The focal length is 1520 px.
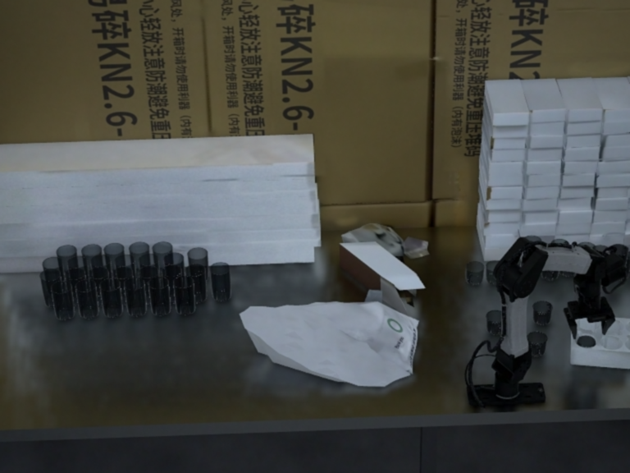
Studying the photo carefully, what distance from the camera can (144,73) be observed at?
4218mm

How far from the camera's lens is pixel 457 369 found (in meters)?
4.025

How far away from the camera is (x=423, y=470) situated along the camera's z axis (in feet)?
13.202

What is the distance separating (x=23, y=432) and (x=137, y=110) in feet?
3.226

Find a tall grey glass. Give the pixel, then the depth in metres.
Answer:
[220,274], 4.225 metres

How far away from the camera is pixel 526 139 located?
420.5 centimetres

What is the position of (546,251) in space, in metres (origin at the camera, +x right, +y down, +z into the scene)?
(0.566, 0.037, 3.697)

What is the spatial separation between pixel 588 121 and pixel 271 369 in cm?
110.2

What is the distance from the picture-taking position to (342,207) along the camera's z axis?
14.815 ft

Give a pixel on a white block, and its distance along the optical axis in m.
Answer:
(490, 231), 4.370 m

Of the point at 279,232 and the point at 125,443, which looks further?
the point at 125,443

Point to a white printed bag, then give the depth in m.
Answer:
[303,343], 4.012 m

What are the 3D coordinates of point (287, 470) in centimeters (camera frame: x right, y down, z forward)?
(-8.7, 73.9, 477.9)

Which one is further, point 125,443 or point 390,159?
point 125,443

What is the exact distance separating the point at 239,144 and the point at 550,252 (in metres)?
1.039

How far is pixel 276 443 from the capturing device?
4886 mm

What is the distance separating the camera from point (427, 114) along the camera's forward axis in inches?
170.37

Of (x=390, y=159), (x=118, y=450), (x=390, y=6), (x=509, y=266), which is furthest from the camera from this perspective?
(x=118, y=450)

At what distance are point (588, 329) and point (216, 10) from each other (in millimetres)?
1333

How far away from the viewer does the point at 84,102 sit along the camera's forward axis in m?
4.268
